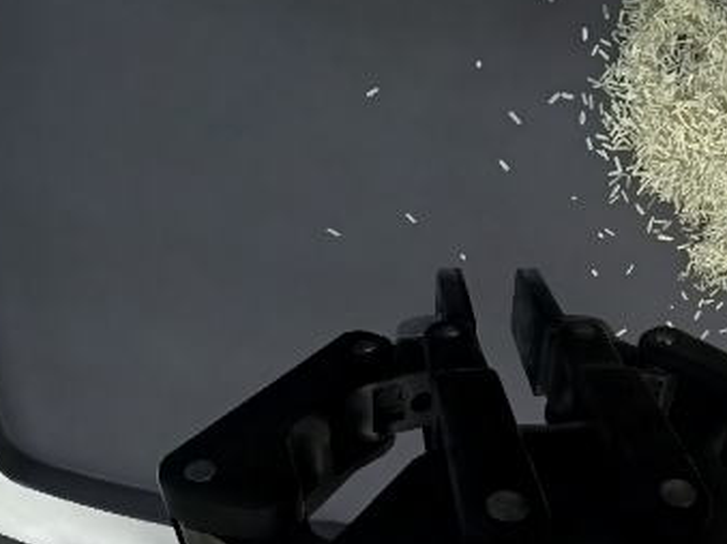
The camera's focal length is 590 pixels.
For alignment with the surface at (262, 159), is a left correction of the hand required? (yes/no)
yes
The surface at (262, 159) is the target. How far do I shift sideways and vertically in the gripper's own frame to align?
left by 88 mm, up by 20 mm
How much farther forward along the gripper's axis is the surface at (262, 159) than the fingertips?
about 107 mm
